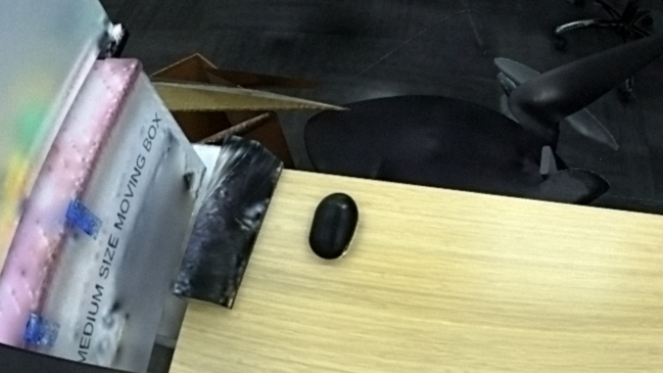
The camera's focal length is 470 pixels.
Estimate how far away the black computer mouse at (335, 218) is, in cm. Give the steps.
Physical size ≈ 9.3 cm
Opposite edges: (324, 259), (343, 193)
Size in pixels = √((343 - 324)² + (259 - 193)²) = 69 px
Distance = focal length × physical size / size in pixels = 470 × 9.3 / 69 = 63.3 cm
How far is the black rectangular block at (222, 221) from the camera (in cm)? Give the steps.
Physical size ≈ 8.7 cm
Opposite edges: (198, 213), (257, 234)
Size in pixels = √((257 - 198)² + (234 - 213)²) = 63 px
Distance = focal length × physical size / size in pixels = 470 × 8.7 / 63 = 64.9 cm
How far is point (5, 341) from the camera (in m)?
0.376
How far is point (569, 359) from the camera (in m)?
0.520
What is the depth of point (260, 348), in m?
0.553
